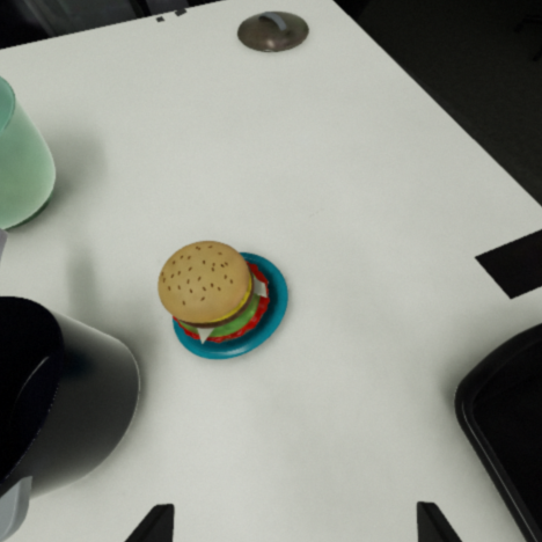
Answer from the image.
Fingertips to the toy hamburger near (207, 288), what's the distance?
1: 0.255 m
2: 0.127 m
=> 2
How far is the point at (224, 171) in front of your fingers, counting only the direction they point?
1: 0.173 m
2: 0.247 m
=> 1
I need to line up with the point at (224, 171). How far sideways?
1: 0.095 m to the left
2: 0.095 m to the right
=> 1
